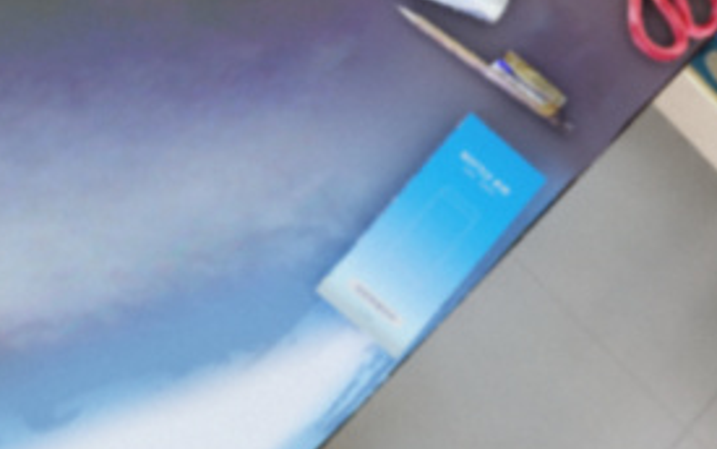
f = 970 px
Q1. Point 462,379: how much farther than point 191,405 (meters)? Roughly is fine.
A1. 0.52 metres.

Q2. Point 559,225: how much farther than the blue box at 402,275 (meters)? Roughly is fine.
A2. 0.58 metres.

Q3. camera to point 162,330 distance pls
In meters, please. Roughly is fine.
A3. 0.77 metres.

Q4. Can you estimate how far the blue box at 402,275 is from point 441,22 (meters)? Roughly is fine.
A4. 0.21 metres.

